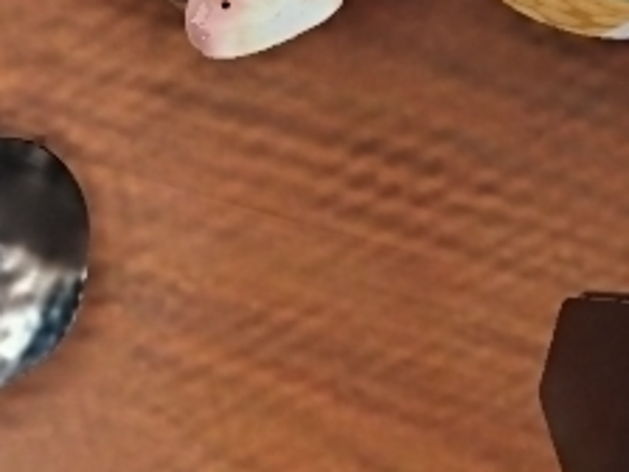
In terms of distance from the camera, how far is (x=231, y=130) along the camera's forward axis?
0.17 metres

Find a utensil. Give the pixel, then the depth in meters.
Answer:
(1, 302), 0.156 meters

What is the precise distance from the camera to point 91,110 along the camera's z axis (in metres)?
0.17

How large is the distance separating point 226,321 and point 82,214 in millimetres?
28

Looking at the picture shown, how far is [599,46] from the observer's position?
0.577ft

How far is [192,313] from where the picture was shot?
0.17 meters

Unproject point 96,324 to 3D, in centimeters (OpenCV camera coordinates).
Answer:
(-3.4, 1.4, 17.0)

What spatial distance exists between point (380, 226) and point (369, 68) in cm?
2.5

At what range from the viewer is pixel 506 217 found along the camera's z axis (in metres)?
0.17

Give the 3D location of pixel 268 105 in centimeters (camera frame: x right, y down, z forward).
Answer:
(-0.7, -2.1, 17.2)

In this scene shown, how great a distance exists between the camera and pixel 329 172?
0.17 metres

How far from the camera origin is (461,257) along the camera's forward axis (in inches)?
6.88

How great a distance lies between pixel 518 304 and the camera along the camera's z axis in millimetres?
176
